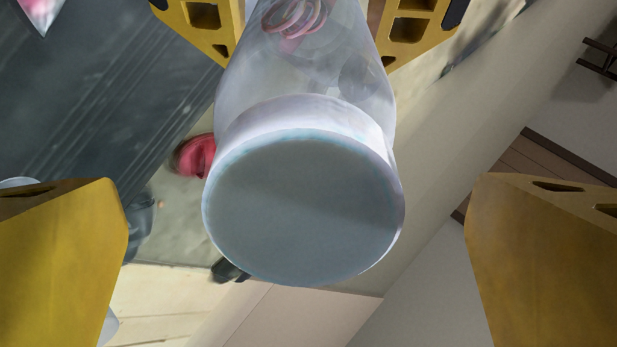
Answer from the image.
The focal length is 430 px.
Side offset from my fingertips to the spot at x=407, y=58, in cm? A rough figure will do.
Right: 4 cm.

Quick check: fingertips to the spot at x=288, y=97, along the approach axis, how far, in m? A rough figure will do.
Roughly 0.01 m.

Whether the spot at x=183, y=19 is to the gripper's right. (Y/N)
N.

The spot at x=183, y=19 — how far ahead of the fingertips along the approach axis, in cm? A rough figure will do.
Roughly 8 cm.

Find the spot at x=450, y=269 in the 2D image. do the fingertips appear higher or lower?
Higher.

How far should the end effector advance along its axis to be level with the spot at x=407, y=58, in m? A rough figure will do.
Roughly 0.09 m.

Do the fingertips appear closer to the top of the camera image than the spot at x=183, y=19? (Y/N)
N.

